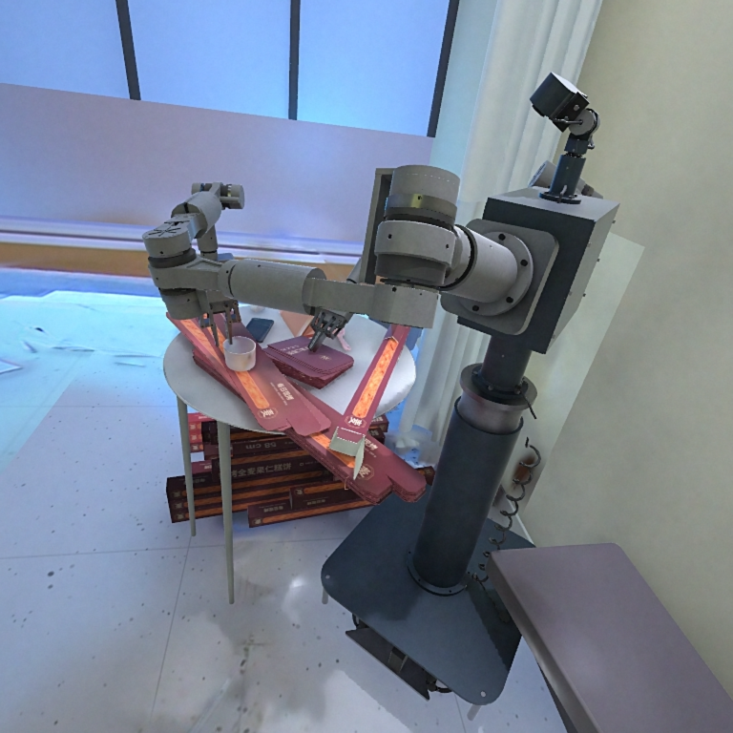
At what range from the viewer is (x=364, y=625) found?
4.000 feet

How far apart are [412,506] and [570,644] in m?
0.599

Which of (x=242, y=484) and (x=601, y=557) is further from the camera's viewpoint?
(x=242, y=484)

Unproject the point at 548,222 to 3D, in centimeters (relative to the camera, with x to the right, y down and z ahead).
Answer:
(26.5, -20.9, 62.2)

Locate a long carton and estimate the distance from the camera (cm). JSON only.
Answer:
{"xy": [291, 476], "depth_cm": 160.9}

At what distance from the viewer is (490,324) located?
618mm

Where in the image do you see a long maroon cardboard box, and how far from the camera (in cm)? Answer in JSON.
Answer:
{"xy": [368, 393], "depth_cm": 94.8}

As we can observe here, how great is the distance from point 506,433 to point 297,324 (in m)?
0.711

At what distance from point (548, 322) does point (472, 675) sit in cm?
87.1

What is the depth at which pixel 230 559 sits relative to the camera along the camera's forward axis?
4.015ft

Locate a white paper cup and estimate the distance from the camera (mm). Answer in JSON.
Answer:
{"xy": [240, 351], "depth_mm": 1102}

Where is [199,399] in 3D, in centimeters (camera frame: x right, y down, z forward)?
(-38.7, 7.7, 99.3)

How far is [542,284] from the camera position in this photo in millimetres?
577

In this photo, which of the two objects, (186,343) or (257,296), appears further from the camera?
(186,343)

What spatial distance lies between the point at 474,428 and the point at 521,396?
0.380ft

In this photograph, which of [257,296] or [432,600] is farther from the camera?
[432,600]

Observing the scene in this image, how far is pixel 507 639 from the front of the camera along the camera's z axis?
3.579ft

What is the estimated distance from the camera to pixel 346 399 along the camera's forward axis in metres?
1.060

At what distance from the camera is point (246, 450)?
62.25 inches

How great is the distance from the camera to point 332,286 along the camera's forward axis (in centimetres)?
50.1
